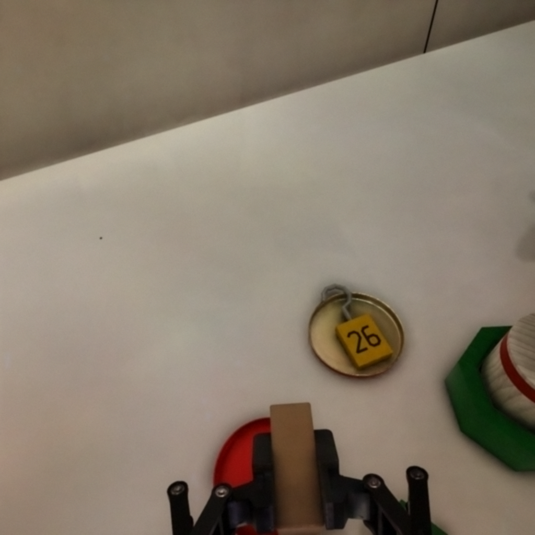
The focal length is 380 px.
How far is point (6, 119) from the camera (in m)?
0.386
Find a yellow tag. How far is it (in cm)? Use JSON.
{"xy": [363, 342], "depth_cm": 25.8}
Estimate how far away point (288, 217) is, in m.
0.354
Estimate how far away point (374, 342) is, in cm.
25.8
